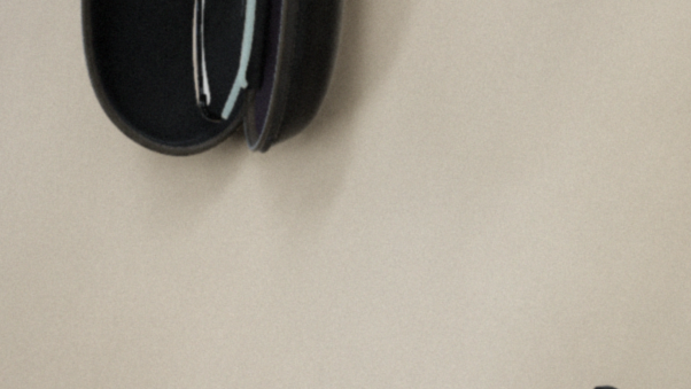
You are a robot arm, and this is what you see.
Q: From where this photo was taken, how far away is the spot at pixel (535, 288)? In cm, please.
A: 24.2
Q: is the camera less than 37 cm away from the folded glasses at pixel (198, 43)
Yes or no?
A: yes
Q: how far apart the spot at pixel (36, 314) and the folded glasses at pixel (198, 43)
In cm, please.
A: 17.3
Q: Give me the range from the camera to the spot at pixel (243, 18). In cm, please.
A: 29.1
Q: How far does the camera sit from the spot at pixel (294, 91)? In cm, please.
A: 23.5
